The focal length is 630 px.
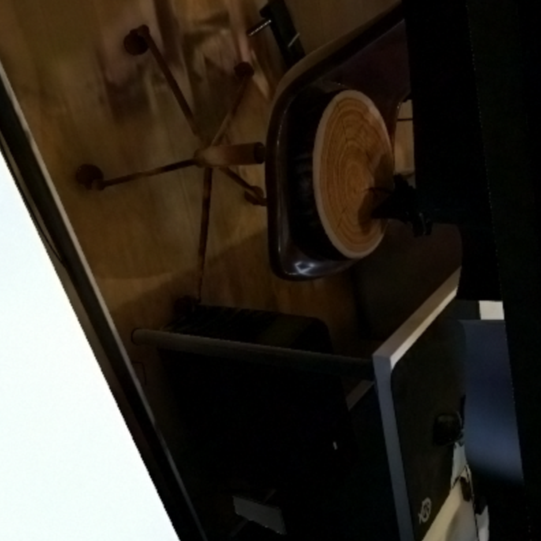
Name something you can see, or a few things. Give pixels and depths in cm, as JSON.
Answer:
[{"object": "round log print cushion", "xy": [328, 190], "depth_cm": 124.5}, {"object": "brown chair", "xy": [332, 67], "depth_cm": 112.8}]

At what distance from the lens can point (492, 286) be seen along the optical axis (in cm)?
93.5

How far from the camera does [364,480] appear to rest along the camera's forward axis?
197.3 cm

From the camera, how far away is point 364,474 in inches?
78.67

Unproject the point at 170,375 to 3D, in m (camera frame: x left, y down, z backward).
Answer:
(0.267, 0.279, -1.666)

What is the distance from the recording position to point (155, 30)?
160.2 centimetres

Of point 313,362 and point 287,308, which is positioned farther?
point 287,308

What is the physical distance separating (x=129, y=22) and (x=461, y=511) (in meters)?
1.393

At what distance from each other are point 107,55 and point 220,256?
621 millimetres

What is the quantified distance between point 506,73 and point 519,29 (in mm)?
45

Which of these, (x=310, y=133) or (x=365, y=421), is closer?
(x=310, y=133)

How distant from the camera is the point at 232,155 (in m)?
1.549

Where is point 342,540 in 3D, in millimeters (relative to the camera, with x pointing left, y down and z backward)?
(-203, 765, -1749)

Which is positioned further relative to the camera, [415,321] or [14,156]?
[14,156]

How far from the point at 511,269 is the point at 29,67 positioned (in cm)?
106.7

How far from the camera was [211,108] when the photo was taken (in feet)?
5.821

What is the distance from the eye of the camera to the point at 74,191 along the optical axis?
1430 mm

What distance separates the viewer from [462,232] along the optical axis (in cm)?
96.4
